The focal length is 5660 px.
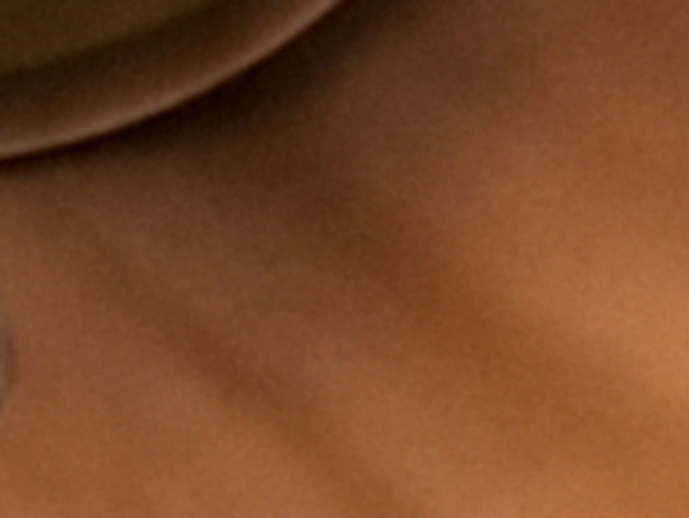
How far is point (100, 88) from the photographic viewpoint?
847mm

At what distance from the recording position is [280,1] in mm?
852

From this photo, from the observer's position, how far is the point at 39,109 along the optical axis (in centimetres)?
84.7

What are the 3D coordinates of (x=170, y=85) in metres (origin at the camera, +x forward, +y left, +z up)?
(0.857, 0.026, 0.026)

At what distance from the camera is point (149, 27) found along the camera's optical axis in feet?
2.747

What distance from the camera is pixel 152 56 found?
0.844m

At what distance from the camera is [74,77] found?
841 mm

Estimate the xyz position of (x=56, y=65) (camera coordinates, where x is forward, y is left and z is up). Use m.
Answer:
(0.837, 0.042, 0.029)

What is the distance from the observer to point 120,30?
2.739 feet

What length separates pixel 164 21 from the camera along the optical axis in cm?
83.8

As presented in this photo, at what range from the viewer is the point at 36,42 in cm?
83.1

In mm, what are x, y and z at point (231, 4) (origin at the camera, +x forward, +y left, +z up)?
(843, 17, 38)
